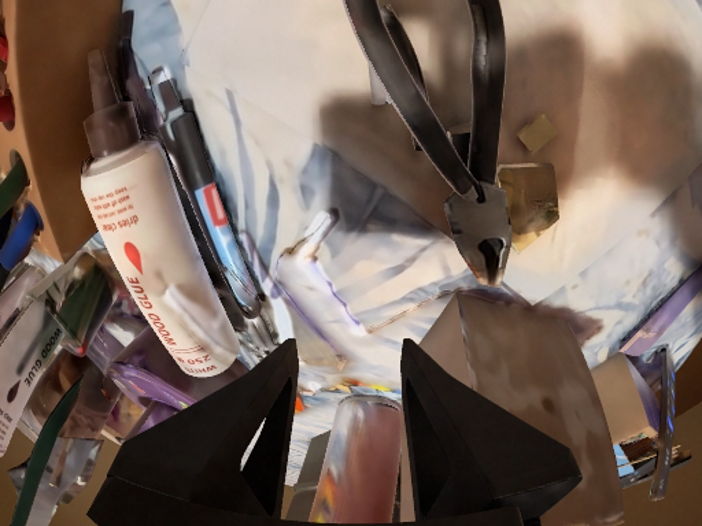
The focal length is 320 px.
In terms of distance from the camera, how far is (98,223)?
0.14 meters

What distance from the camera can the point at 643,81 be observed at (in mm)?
96

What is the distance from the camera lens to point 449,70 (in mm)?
124

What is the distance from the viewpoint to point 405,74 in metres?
0.09

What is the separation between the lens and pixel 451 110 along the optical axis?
13.6 cm

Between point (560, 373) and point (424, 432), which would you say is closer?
point (424, 432)

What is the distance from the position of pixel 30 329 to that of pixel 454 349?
1.111ft

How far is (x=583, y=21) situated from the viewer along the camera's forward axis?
3.55 inches

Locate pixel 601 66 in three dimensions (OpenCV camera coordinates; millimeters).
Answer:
(126, -99, 101)

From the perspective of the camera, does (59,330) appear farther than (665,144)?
Yes

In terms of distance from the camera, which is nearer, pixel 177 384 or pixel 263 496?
pixel 263 496

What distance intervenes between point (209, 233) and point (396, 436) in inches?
10.14

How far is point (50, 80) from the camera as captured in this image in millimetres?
92

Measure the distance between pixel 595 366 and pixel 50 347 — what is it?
1.703 feet

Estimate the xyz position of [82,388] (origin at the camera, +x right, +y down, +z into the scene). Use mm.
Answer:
(-351, 164, 285)

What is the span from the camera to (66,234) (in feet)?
0.48

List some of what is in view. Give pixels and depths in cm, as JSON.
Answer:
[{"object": "marker pen", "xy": [239, 281], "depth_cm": 21.0}, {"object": "dark grey pliers", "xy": [483, 239], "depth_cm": 14.2}, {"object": "white glue bottle", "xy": [184, 296], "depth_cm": 18.8}]

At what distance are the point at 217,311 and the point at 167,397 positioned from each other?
136mm
